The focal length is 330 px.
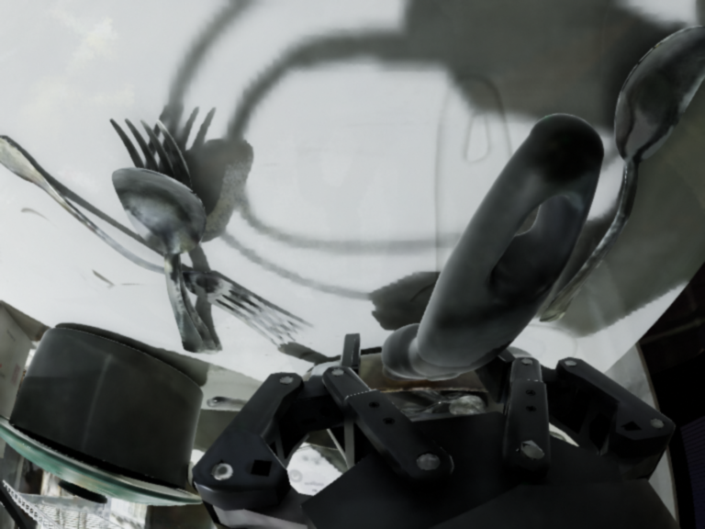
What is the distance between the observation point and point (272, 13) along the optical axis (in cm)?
6.8

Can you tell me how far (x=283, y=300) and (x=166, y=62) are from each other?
124 millimetres

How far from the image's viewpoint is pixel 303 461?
0.340 m

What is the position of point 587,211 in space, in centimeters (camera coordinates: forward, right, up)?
(4.5, 3.9, 0.9)

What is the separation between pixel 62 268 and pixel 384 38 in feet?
0.699

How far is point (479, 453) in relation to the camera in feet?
0.241

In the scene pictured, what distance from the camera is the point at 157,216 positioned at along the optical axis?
0.114 m

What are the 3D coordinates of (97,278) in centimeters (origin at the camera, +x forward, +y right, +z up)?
(15.9, -15.2, -0.9)

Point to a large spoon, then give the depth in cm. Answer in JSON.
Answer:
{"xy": [668, 91], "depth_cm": 6.7}

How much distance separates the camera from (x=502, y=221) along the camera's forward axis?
0.163ft

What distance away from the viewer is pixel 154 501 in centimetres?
18.2

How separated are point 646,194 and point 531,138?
122 mm

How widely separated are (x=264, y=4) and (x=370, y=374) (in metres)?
0.178

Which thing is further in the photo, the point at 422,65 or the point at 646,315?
the point at 646,315

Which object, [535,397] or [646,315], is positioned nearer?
[535,397]

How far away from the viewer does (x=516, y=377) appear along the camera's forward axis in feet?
0.343

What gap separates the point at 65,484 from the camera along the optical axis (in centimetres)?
17.2

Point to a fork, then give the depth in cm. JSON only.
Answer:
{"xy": [215, 288], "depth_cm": 15.9}

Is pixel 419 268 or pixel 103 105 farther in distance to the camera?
pixel 419 268

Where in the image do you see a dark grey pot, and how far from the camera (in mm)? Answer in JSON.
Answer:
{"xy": [113, 395], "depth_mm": 190}
